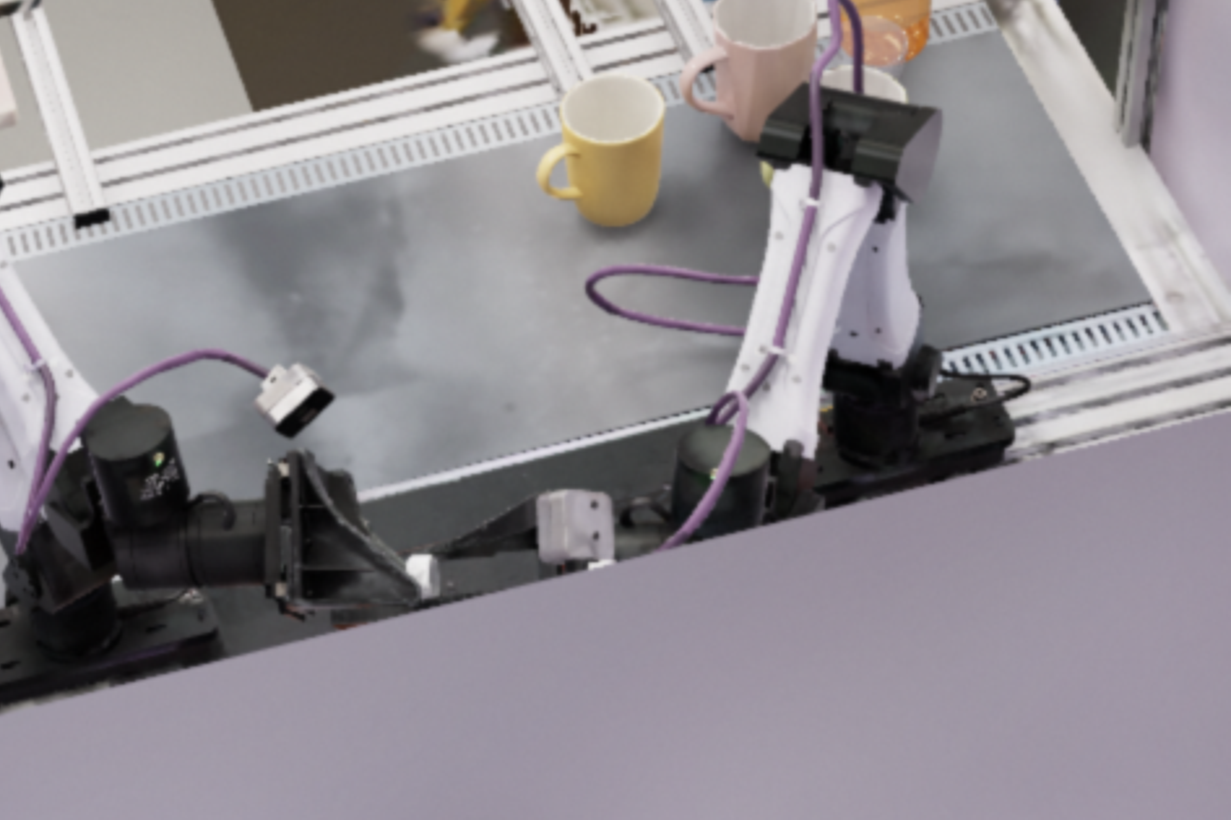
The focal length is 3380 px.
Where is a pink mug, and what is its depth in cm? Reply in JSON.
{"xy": [766, 61], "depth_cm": 268.8}
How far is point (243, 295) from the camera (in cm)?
272.8
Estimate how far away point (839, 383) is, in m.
2.426
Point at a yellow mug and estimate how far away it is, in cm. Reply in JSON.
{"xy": [592, 147], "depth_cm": 265.1}
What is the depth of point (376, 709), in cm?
134.1
